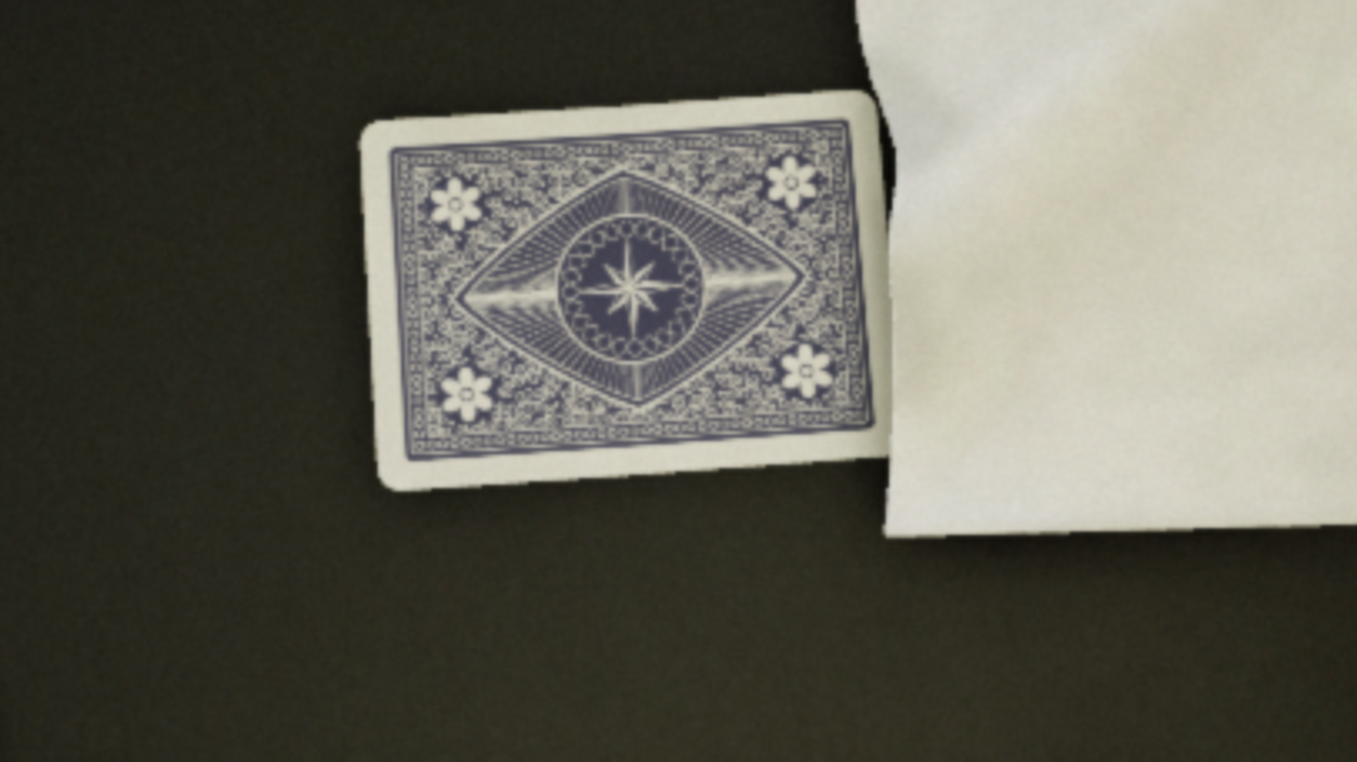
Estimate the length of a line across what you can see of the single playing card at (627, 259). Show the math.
Physical span ≈ 6.3 cm
Opposite edges: (617, 107), (641, 474)
Apparent span = √((641 − 617)² + (474 − 107)²) = 368 px
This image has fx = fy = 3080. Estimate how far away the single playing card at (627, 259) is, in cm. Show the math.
Distance = focal length × physical span ÷ apparent span = 3080 × 6.3 ÷ 368 = 52.7 cm
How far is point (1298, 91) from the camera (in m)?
0.523
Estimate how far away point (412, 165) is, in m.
0.521
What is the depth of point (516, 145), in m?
0.523
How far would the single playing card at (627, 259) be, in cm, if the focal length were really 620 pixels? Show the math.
Distance = focal length × physical span ÷ apparent span = 620 × 6.3 ÷ 368 = 10.6 cm
